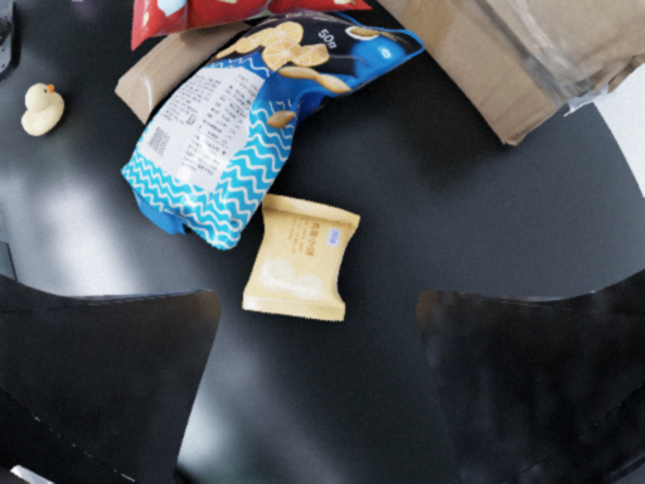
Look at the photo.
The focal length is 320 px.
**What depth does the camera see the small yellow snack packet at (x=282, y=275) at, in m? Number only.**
0.194

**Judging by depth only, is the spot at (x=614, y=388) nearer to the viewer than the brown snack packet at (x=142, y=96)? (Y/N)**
Y

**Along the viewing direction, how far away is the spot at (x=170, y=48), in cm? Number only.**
21.3

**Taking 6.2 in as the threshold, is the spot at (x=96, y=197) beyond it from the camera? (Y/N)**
Y

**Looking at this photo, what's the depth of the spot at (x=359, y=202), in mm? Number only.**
229

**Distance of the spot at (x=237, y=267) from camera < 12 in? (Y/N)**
Y

